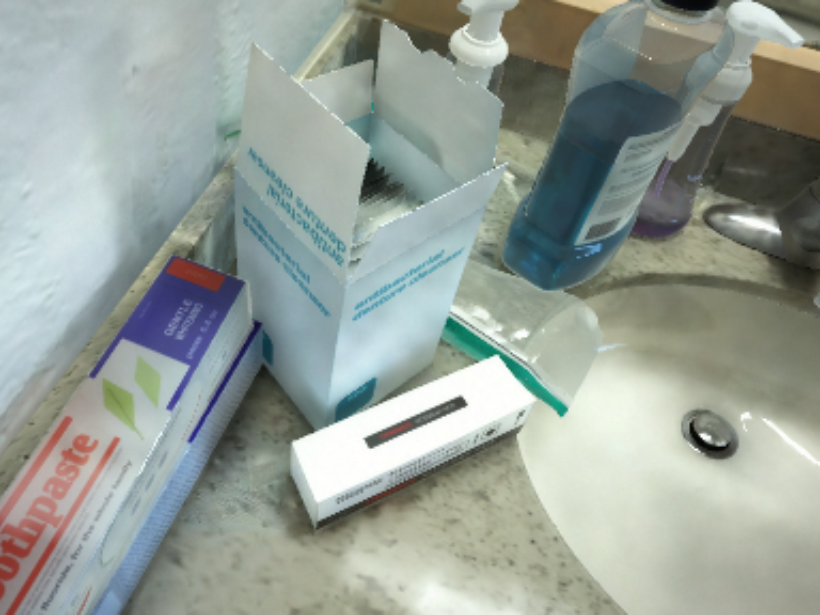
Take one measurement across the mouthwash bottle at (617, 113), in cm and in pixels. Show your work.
Real size ≈ 21.6 cm
Edges: (523, 279), (677, 8)
Size in pixels = sqrt((677 - 523)^2 + (279 - 8)^2) = 312 px
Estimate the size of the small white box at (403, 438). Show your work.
Real size ≈ 15.8 cm
Edges: (298, 488), (520, 383)
Size in pixels = sqrt((520 - 298)^2 + (488 - 383)^2) = 246 px
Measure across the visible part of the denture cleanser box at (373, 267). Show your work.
Real size ≈ 21.8 cm
Edges: (366, 59), (378, 401)
Size in pixels = sqrt((378 - 366)^2 + (401 - 59)^2) = 342 px
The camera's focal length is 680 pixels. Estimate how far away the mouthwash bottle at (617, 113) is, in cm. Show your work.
Depth = focal length * real size / size in pixels = 680 * 21.6 / 312 = 47.1 cm
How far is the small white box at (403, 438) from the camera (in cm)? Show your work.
Depth = focal length * real size / size in pixels = 680 * 15.8 / 246 = 43.7 cm
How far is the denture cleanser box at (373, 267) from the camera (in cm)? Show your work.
Depth = focal length * real size / size in pixels = 680 * 21.8 / 342 = 43.3 cm
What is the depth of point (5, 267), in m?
0.310
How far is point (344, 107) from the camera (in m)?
0.405
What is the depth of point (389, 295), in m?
0.370
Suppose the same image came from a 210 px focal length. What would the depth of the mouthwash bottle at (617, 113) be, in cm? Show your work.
Depth = focal length * real size / size in pixels = 210 * 21.6 / 312 = 14.5 cm
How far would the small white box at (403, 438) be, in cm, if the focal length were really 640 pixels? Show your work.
Depth = focal length * real size / size in pixels = 640 * 15.8 / 246 = 41.1 cm
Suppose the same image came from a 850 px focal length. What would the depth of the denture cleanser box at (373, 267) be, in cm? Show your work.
Depth = focal length * real size / size in pixels = 850 * 21.8 / 342 = 54.2 cm
